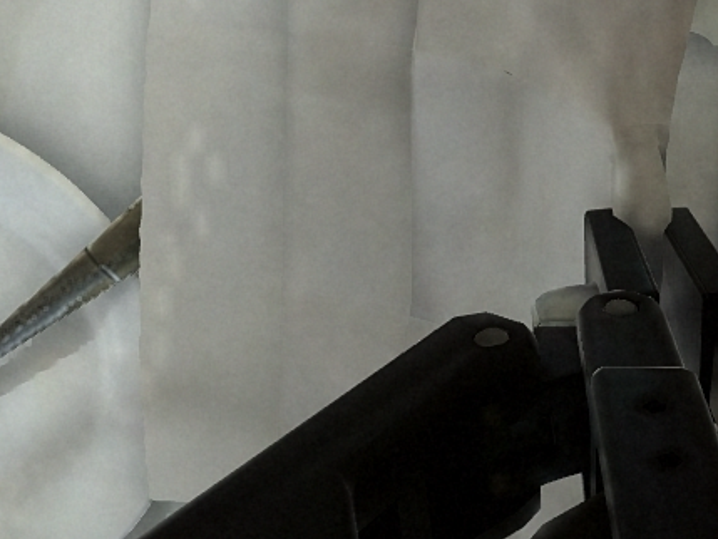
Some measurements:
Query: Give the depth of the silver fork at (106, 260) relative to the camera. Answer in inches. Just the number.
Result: 10.4
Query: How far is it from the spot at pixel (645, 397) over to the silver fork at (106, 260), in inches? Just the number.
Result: 7.7
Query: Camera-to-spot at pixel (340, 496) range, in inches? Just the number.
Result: 3.7
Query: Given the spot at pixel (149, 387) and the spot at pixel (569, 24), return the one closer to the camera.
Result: spot at pixel (569, 24)
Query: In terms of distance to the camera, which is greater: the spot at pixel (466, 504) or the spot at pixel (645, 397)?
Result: spot at pixel (466, 504)
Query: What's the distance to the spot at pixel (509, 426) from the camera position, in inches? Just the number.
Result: 4.8
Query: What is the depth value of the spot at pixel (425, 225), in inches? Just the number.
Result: 9.1
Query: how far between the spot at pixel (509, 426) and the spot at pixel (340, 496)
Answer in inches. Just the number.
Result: 1.4
